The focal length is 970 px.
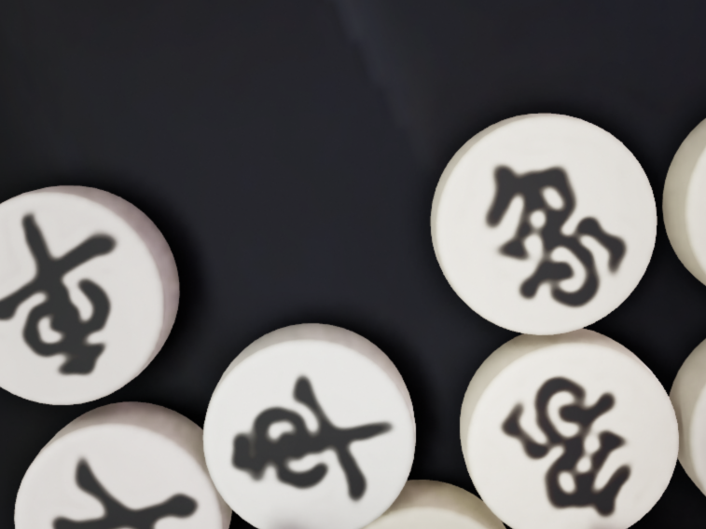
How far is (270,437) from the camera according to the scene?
0.391ft

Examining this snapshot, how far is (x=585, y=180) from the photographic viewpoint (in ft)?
0.373

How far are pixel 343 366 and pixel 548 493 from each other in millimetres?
30

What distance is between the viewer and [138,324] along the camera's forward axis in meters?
0.117

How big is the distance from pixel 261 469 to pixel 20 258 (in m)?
0.039

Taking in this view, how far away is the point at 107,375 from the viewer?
11.8cm

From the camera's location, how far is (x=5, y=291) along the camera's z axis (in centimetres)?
11.7

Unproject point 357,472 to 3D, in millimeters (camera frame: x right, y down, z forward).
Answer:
(1, 26, 120)

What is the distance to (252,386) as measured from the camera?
11.8 centimetres

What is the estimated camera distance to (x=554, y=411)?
0.388 feet

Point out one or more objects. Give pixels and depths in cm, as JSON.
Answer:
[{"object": "black elephant", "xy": [584, 406], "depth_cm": 11.8}]

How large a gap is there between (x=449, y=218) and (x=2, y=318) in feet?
0.180

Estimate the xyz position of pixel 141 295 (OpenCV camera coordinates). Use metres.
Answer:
(-0.025, 0.004, 0.117)

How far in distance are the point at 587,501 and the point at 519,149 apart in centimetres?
4.4

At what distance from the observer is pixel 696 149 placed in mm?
116
